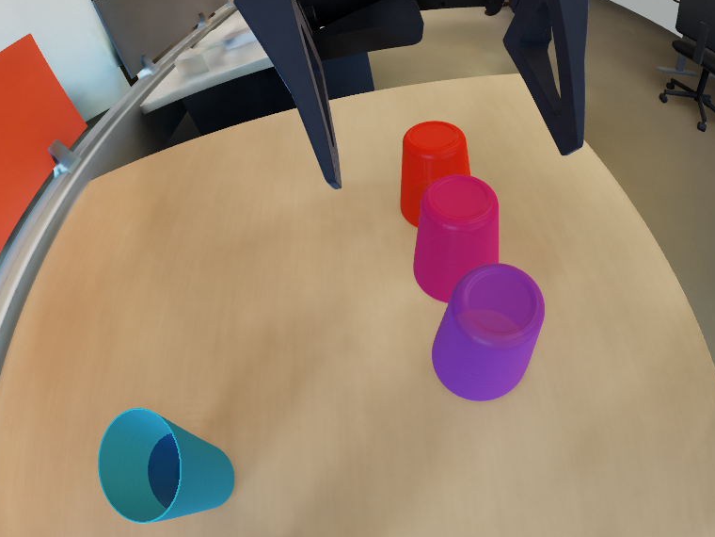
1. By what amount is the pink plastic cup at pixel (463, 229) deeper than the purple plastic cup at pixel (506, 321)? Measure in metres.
Approximately 0.043 m
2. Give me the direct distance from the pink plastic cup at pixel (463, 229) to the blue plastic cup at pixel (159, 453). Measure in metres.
Approximately 0.275 m
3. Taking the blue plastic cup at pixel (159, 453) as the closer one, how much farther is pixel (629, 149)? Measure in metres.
Approximately 1.104 m
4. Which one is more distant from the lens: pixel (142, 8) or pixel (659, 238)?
Pixel (659, 238)
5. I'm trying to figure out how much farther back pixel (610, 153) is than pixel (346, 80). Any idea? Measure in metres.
Approximately 0.283 m
